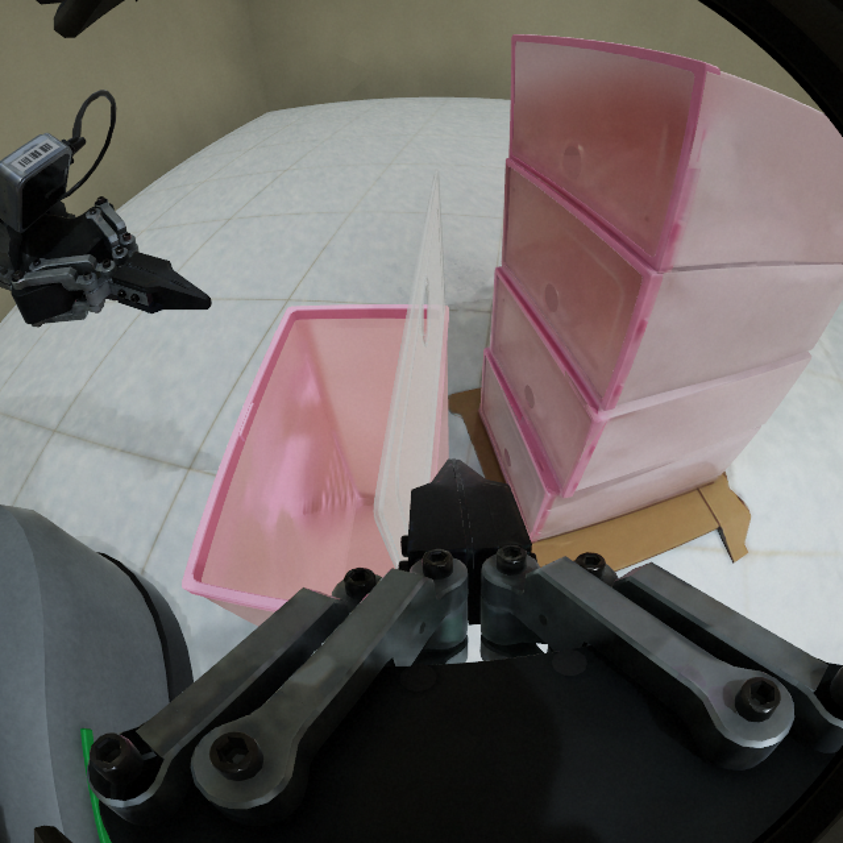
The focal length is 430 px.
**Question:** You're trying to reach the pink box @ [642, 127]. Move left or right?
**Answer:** right

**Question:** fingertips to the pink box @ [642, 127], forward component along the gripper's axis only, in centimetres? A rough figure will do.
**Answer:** around 8 cm

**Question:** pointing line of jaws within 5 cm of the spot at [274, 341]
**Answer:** no

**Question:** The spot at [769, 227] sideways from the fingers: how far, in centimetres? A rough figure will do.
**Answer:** right: 20 cm

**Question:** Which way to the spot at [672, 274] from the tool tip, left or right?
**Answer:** right

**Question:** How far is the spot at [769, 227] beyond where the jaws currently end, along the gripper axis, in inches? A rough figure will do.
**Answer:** around 3 in

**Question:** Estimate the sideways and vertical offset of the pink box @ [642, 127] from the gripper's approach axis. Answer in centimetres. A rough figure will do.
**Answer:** right: 10 cm / up: 15 cm

